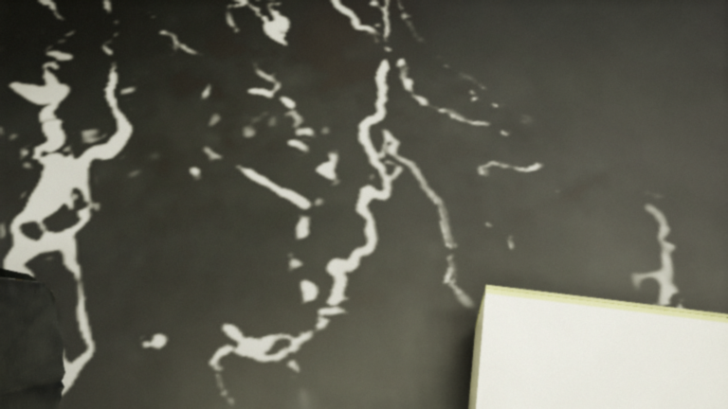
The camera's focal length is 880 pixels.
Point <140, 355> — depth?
In this image, the depth of point <140, 355> is roughly 17.4 cm.

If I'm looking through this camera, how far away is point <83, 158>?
The scene depth at point <83, 158> is 19.6 cm.

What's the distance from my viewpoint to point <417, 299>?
The range from the camera to point <417, 299> is 17.9 cm.

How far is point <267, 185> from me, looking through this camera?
The estimated depth of point <267, 185> from the camera is 19.2 cm.

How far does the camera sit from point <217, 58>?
Point <217, 58> sits 20.9 cm from the camera.

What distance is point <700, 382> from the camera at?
The camera is separated from point <700, 382> by 14.9 cm.

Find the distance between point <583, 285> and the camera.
The distance between the lens and point <583, 285> is 18.0 cm.

